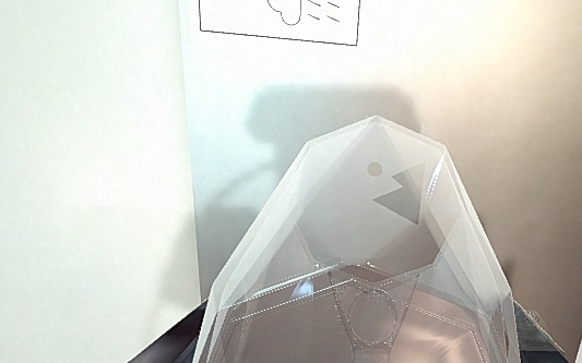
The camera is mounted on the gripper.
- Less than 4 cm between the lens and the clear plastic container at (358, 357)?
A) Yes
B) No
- B) No
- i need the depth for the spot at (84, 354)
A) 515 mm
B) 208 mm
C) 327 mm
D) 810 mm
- C) 327 mm
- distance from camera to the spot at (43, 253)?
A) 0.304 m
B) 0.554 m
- A) 0.304 m
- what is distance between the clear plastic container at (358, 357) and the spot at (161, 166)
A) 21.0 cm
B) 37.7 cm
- A) 21.0 cm
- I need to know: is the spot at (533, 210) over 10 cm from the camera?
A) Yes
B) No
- A) Yes
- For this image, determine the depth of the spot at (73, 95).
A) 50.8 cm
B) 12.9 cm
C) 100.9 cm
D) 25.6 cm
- D) 25.6 cm
